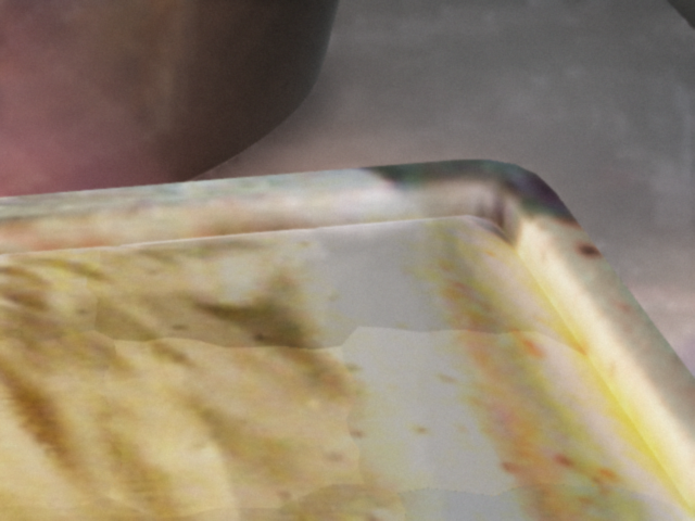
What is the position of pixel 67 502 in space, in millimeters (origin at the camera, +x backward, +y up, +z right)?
(-322, -42, -49)

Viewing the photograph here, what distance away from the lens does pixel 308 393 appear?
0.353 m

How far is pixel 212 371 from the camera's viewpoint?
0.357 m

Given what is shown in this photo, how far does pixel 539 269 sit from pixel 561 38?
22.4 centimetres

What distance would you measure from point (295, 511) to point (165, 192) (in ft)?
0.379

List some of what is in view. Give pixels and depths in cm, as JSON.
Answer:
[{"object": "yellowish beige food", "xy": [240, 303], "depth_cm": 37.9}]

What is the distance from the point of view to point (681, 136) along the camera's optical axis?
56.0 centimetres

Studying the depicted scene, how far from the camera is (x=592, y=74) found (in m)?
0.593

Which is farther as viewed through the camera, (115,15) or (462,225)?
(115,15)

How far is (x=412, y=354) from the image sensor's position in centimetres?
36.6

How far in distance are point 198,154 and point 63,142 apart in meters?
0.045

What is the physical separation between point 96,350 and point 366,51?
0.870 feet

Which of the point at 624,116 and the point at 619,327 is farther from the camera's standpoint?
the point at 624,116

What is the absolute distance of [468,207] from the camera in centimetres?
42.6

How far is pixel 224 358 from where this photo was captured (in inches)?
14.23

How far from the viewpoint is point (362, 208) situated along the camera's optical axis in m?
0.421

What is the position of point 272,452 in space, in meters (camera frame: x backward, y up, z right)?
(-0.337, -0.035, -0.014)

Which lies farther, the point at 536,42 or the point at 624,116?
the point at 536,42
